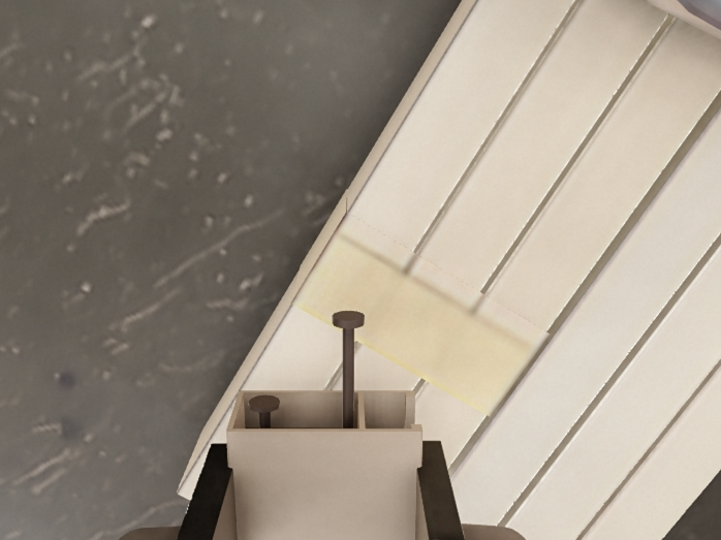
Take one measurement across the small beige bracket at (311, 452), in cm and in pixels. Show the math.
Actual span ≈ 4.1 cm
Endpoints: (227, 452), (422, 452)
Apparent span = 422 - 227 = 195 px
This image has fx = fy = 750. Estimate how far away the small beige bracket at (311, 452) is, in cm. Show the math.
Depth = focal length * actual span / apparent span = 750 * 4.1 / 195 = 15.8 cm
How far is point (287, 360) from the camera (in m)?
0.207
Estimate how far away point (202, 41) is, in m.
0.222
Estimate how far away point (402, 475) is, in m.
0.159
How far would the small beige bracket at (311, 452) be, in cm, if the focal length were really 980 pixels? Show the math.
Depth = focal length * actual span / apparent span = 980 * 4.1 / 195 = 20.6 cm
